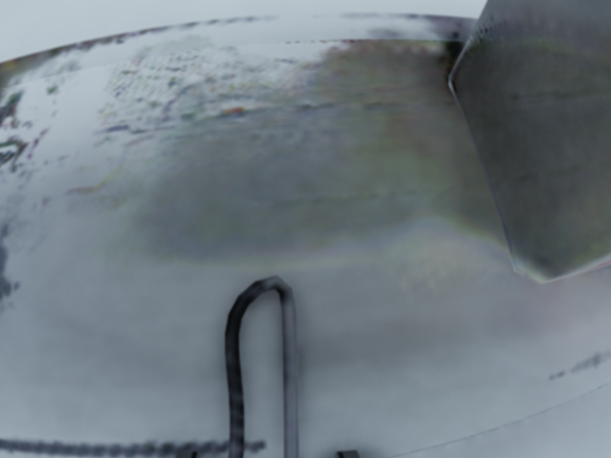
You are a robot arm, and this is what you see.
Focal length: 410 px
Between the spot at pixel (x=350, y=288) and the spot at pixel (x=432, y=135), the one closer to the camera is the spot at pixel (x=350, y=288).
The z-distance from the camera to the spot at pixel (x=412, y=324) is 0.151 m.
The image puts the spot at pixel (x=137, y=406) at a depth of 0.131 m.
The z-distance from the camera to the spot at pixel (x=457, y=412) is 0.140 m.
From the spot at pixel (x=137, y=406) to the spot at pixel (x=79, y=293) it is 0.050 m.
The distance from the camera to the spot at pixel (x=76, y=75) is 0.181 m.
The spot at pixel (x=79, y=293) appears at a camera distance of 0.143 m.
